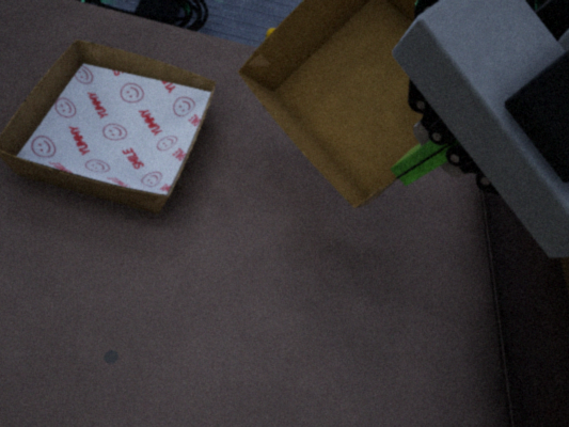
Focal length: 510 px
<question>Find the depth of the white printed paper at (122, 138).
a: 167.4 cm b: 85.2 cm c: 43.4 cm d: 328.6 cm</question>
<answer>c</answer>
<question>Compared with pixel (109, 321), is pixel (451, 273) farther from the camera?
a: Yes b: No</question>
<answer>a</answer>
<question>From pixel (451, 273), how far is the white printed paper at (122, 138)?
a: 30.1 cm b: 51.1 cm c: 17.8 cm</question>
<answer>a</answer>
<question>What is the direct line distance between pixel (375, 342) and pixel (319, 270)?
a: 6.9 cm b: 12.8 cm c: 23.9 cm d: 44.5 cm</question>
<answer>a</answer>
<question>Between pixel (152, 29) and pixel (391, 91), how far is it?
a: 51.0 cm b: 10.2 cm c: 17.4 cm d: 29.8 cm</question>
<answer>d</answer>
